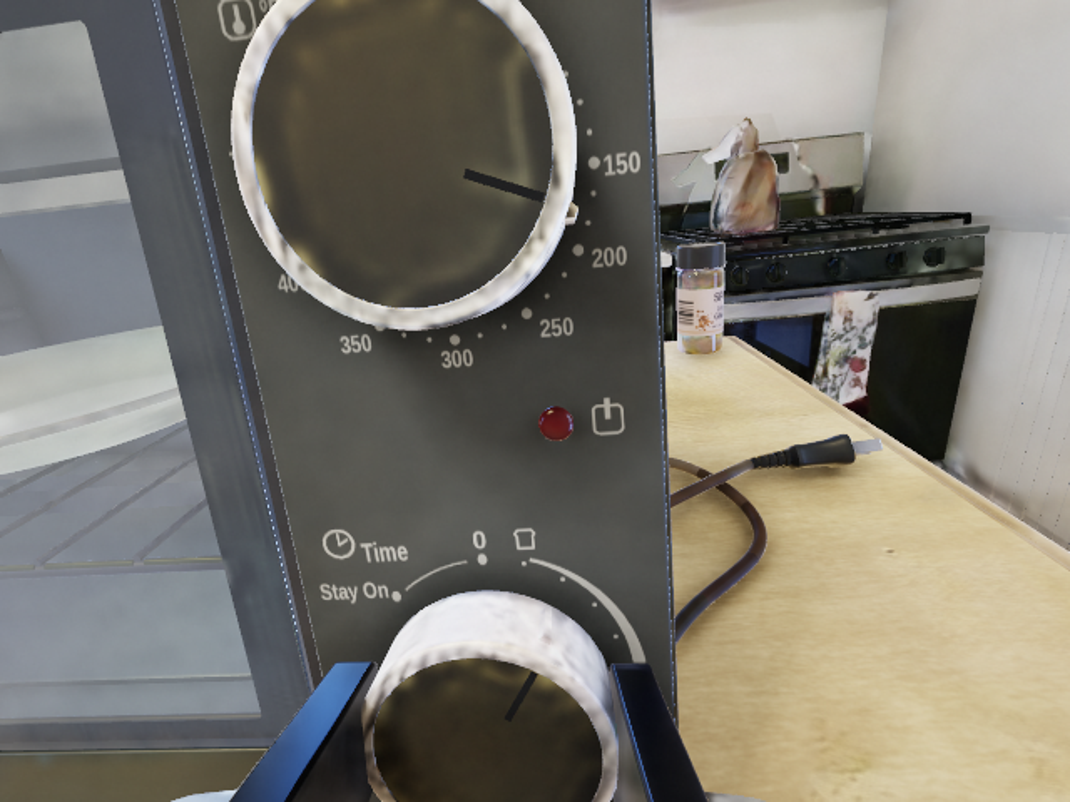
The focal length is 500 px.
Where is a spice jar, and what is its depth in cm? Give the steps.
Position in the image: (696, 318)
Edges: (700, 242), (700, 353)
Span in pixels = 353 - 242 = 111 px
Actual span ≈ 10.4 cm
Distance from the camera = focal length * actual span / span in pixels = 500 * 10.4 / 111 = 46.8 cm
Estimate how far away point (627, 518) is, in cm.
8.7
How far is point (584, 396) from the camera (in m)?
0.08
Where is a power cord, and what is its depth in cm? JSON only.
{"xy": [828, 453], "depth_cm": 26.4}
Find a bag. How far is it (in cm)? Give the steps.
Position in the image: (739, 203)
Edges: (735, 125), (748, 232)
Span in pixels = sqrt((748 - 735)^2 + (232 - 125)^2) = 108 px
Actual span ≈ 27.5 cm
Distance from the camera = focal length * actual span / span in pixels = 500 * 27.5 / 108 = 127.3 cm
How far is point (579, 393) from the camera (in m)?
0.08
